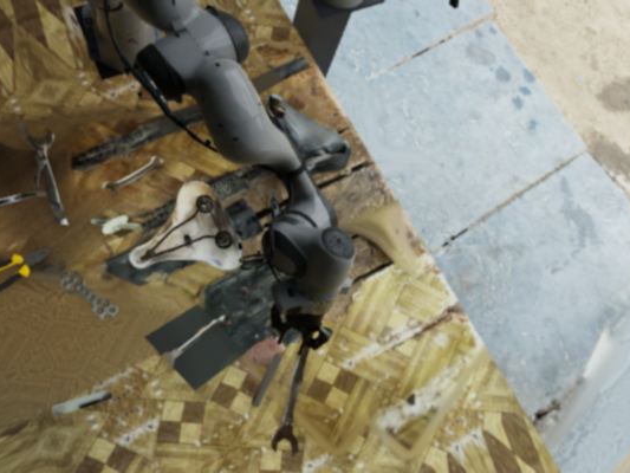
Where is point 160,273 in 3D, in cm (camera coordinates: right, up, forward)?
(-35.6, -8.6, 157.9)

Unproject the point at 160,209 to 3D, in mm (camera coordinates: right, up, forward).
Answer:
(-366, 63, 1624)

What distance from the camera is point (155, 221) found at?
161.3cm

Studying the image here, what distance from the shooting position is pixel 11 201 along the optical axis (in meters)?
1.548

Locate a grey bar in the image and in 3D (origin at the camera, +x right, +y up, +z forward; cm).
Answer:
(273, 365), at (-9.3, -29.1, 155.3)

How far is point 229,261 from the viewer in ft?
5.276

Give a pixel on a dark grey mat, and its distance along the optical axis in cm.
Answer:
[214,352], 155.4 cm

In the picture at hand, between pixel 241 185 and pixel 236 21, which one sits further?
pixel 241 185

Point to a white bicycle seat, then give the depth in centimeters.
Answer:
(206, 226), 162.8 centimeters

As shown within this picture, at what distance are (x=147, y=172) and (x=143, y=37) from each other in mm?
318

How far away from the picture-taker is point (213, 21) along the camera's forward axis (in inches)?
48.98

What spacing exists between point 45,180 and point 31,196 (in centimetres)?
5.1

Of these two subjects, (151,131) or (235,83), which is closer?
(235,83)

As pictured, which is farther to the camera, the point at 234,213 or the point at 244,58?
the point at 234,213

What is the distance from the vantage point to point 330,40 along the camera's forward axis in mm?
2133

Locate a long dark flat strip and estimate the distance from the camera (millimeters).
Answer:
(149, 129), 1678 millimeters

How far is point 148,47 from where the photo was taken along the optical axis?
1220 millimetres

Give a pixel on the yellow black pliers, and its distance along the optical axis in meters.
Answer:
(0,286), 1.492 meters

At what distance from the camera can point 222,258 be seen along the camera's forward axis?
5.285ft

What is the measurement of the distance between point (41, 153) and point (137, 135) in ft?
0.735

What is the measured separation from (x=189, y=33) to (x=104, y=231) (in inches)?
21.87

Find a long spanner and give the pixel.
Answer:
(296,381)

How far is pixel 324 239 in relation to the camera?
1.264 metres
